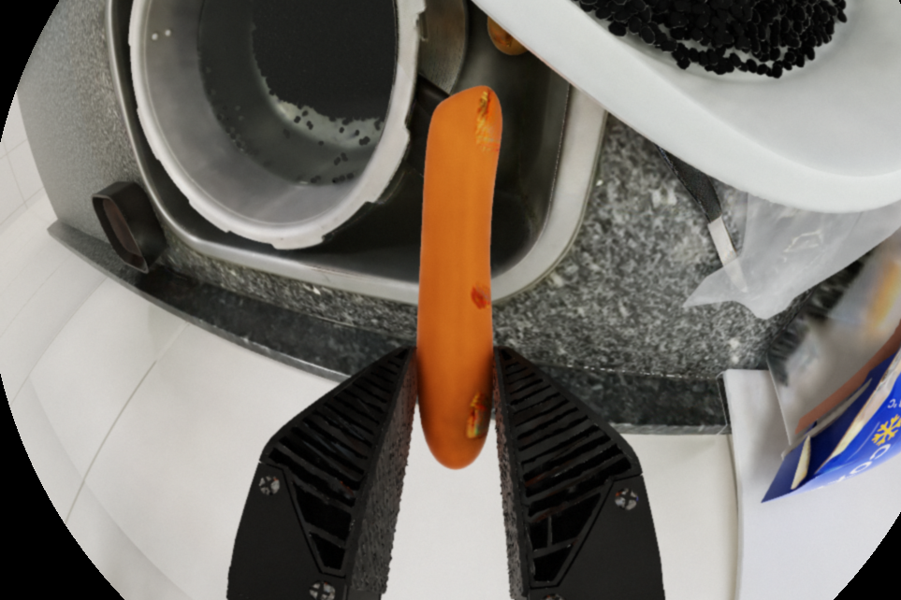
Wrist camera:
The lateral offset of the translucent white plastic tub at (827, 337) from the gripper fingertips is 26.7 centimeters right.
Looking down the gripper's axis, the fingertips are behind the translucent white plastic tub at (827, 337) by 2.8 centimeters.
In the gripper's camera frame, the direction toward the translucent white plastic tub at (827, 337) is down.
